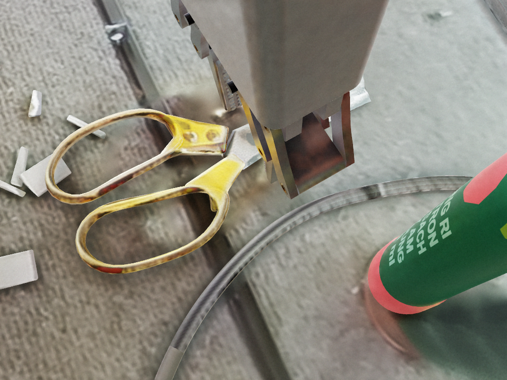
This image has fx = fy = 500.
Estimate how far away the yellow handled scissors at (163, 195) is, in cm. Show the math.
Actual span ~ 9.1 cm
Edge pixels: (128, 109), (187, 254)
Span in pixels = sqrt((187 - 128)**2 + (254 - 109)**2) = 157 px
Depth = focal length * actual span / span in pixels = 500 * 9.1 / 157 = 29.0 cm
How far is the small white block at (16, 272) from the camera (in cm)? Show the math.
Actual span ~ 1.7 cm
Edge pixels: (12, 253), (19, 284)
Span in pixels = sqrt((19 - 12)**2 + (284 - 253)**2) = 32 px
Depth = focal length * actual span / span in pixels = 500 * 1.7 / 32 = 26.6 cm
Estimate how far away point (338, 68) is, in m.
0.148
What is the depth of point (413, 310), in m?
0.261
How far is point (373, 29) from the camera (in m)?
0.137
